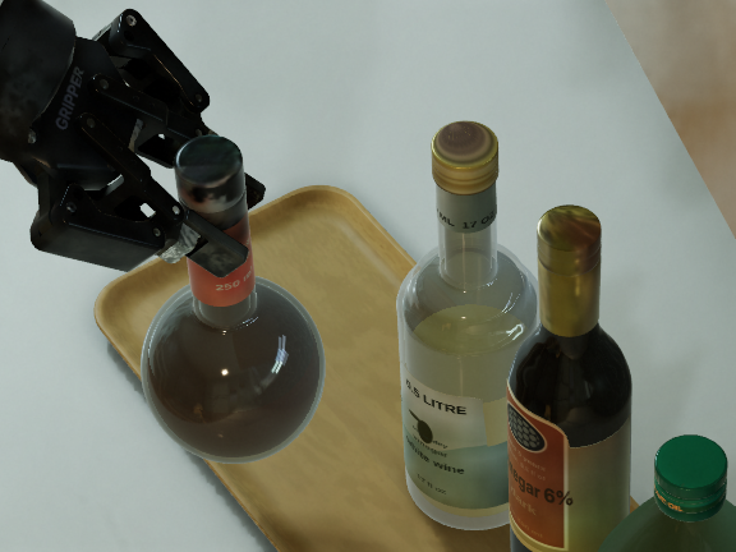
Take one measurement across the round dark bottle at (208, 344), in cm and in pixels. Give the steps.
Actual span ≈ 8.6 cm
Endpoints: (142, 379), (297, 299)
Span in pixels = √((297 − 142)² + (379 − 299)²) = 174 px
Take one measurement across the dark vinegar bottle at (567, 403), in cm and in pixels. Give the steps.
Actual span ≈ 5.9 cm
Endpoints: (507, 403), (632, 403)
Span in pixels = 632 − 507 = 125 px
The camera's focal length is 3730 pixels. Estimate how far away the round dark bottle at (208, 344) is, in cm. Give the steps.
Depth = focal length × actual span / span in pixels = 3730 × 8.6 / 174 = 184.4 cm
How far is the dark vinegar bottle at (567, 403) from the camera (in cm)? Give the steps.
Depth = focal length × actual span / span in pixels = 3730 × 5.9 / 125 = 176.1 cm
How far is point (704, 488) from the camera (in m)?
1.58
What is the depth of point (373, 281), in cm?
199.0
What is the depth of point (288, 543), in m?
1.87
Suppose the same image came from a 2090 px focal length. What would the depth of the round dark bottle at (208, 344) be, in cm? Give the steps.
Depth = focal length × actual span / span in pixels = 2090 × 8.6 / 174 = 103.3 cm
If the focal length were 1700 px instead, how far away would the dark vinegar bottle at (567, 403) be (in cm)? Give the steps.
Depth = focal length × actual span / span in pixels = 1700 × 5.9 / 125 = 80.2 cm
